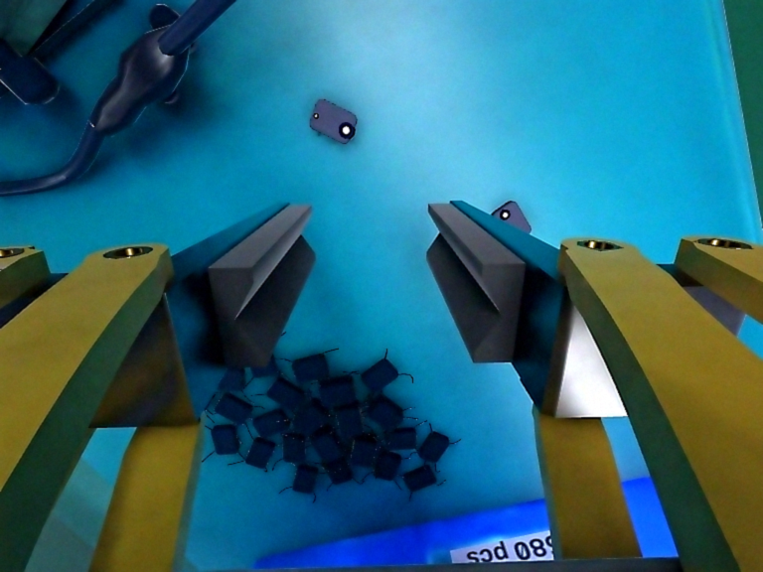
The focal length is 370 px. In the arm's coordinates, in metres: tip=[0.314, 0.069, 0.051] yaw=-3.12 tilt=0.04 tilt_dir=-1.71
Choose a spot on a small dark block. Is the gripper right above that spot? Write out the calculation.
Small dark block: at (342, 132)
Where the gripper would land: (370, 213)
Error right in the image ≈ -0.012 m
Error up in the image ≈ 0.035 m
Image right, in the arm's axes = (cos(yaw), sin(yaw)) = (cos(-3.12), sin(-3.12)) = (-1.000, -0.022)
Image up, in the arm's axes = (-sin(yaw), cos(yaw)) = (0.022, -1.000)
Move = error right × image right + error up × image up = -0.012 × (-1.000, -0.022) + 0.035 × (0.022, -1.000) = (0.013, -0.035) m
Goal = tip + move = (0.314, 0.069) + (0.013, -0.035) = (0.327, 0.034) m
Length of the move = √(0.013² + (-0.035)²) = 0.037 m
Lined up (within 0.02 m)? 0.037 ≥ 0.02, so no
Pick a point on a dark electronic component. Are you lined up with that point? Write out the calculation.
Dark electronic component: at (381, 412)
Where the gripper would land: (370, 213)
Error right in the image ≈ 0.003 m
Error up in the image ≈ -0.106 m
Image right, in the arm's axes = (cos(yaw), sin(yaw)) = (cos(-3.12), sin(-3.12)) = (-1.000, -0.022)
Image up, in the arm's axes = (-sin(yaw), cos(yaw)) = (0.022, -1.000)
Move = error right × image right + error up × image up = 0.003 × (-1.000, -0.022) + (-0.106) × (0.022, -1.000) = (-0.005, 0.106) m
Goal = tip + move = (0.314, 0.069) + (-0.005, 0.106) = (0.309, 0.175) m
Length of the move = √((-0.005)² + 0.106²) = 0.106 m
Lined up (within 0.02 m)? 0.106 ≥ 0.02, so no
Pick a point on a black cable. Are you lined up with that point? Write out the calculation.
Black cable: at (140, 76)
Where the gripper would land: (370, 213)
Error right in the image ≈ -0.076 m
Error up in the image ≈ 0.052 m
Image right, in the arm's axes = (cos(yaw), sin(yaw)) = (cos(-3.12), sin(-3.12)) = (-1.000, -0.022)
Image up, in the arm's axes = (-sin(yaw), cos(yaw)) = (0.022, -1.000)
Move = error right × image right + error up × image up = -0.076 × (-1.000, -0.022) + 0.052 × (0.022, -1.000) = (0.077, -0.050) m
Goal = tip + move = (0.314, 0.069) + (0.077, -0.050) = (0.391, 0.019) m
Length of the move = √(0.077² + (-0.050)²) = 0.092 m
Lined up (within 0.02 m)? 0.092 ≥ 0.02, so no
